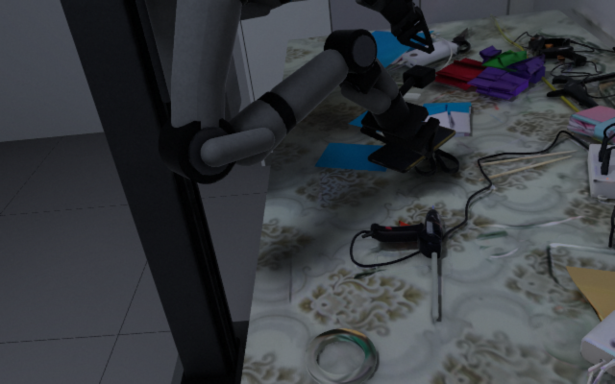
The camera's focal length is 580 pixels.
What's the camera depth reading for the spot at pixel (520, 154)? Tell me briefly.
3.7 feet.
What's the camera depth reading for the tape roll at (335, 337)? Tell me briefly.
2.6 feet.
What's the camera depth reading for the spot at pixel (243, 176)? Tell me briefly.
8.9 feet.
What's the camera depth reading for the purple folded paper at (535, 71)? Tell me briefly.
4.6 feet.
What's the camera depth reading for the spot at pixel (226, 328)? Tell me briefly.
4.3 feet.
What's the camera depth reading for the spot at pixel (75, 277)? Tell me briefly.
7.2 feet.
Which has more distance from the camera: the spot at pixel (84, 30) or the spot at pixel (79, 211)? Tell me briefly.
The spot at pixel (79, 211) lies farther out.
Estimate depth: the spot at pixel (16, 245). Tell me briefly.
8.0 feet or so.
